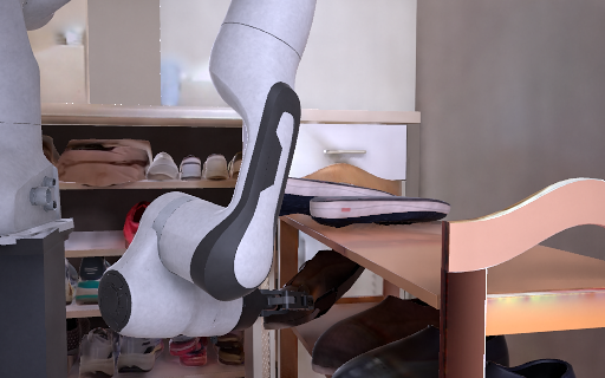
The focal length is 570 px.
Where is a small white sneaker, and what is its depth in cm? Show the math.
Location: (188, 169)
Edges: (189, 155), (191, 179)
Apparent size = √((191 − 189)² + (179 − 155)²) = 24 px
Physical size ≈ 6.2 cm
Distance from the camera = focal length × physical size ÷ apparent size = 570 × 6.2 ÷ 24 = 147.2 cm
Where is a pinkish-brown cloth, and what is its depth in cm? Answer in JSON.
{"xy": [78, 156], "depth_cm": 139.5}
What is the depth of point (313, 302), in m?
0.89
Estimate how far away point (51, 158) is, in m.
1.45
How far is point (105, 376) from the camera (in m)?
1.43
